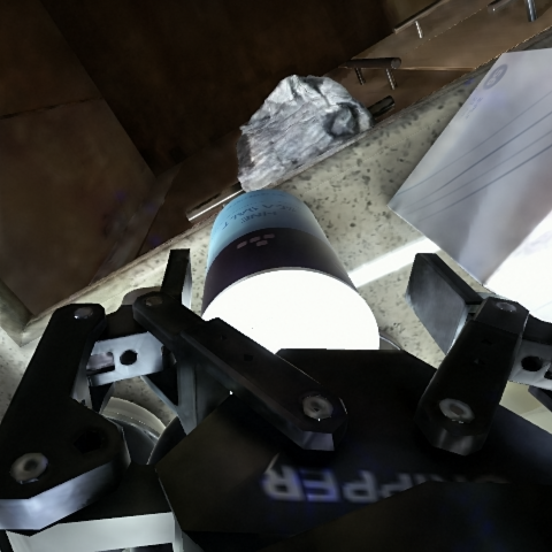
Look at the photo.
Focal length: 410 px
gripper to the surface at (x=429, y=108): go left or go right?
right
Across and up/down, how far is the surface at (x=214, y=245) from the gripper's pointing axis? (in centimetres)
3.6 left; 2.7 down
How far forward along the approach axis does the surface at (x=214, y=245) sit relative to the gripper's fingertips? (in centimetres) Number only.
7.6
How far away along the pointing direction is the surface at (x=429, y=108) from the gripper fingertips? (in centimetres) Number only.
13.9
